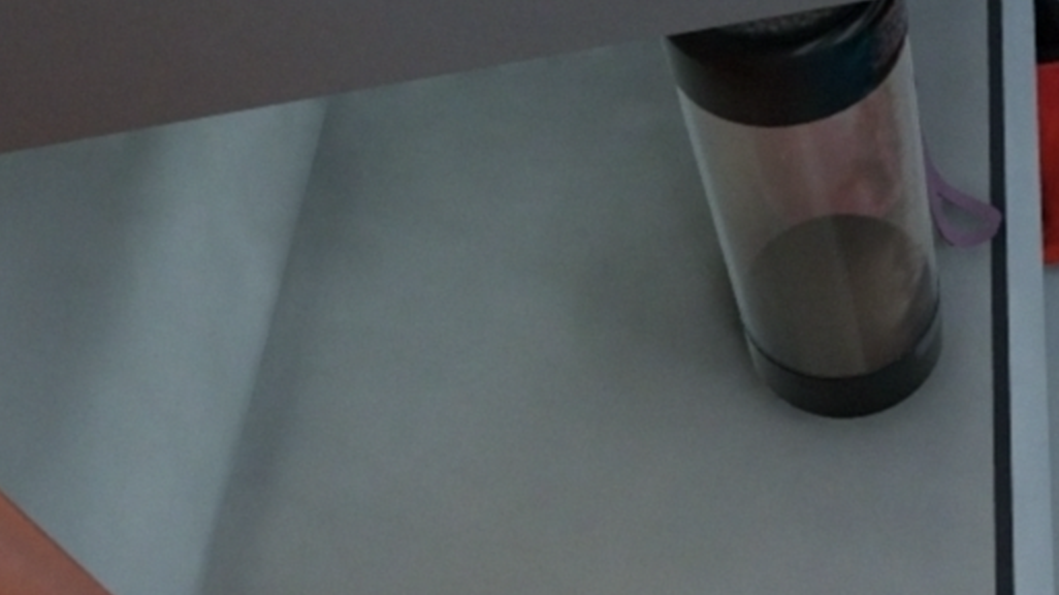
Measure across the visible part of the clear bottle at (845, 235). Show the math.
Real size ≈ 6.9 cm
Endpoints: (727, 262), (928, 217)
Size in pixels = √((928 − 727)² + (262 − 217)²) = 206 px
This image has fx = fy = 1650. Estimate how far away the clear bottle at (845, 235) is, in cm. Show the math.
Distance = focal length × real size ÷ size in pixels = 1650 × 6.9 ÷ 206 = 55.3 cm
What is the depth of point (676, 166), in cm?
70.7
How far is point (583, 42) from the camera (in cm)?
28.7
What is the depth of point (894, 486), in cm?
59.4
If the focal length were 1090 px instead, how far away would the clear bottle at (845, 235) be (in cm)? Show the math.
Distance = focal length × real size ÷ size in pixels = 1090 × 6.9 ÷ 206 = 36.5 cm
